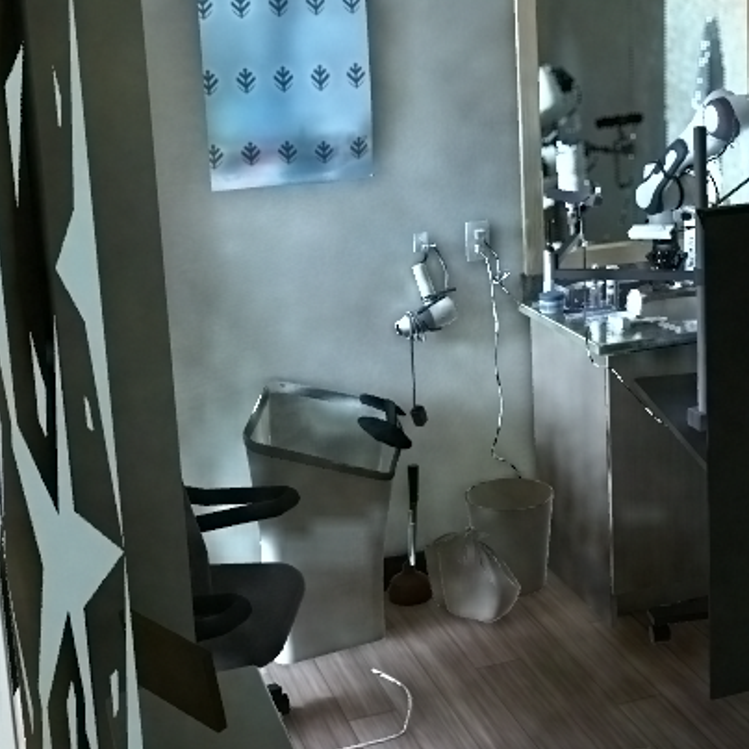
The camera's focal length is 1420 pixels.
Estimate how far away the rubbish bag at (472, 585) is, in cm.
389.1
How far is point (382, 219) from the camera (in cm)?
401.1
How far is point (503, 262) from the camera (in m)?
4.171
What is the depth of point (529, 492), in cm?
426.8
